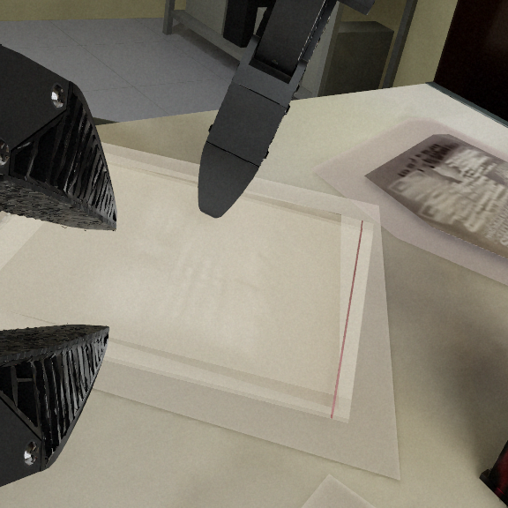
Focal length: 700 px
- Vertical TCP aim correction toward the flat bag located at (228, 391) (wrist cam): down
- the flat bag located at (228, 391) forward distance from tips along the approach axis: 75 millimeters
- the flat bag located at (228, 391) side-to-side offset from the jaws: right: 19 millimeters
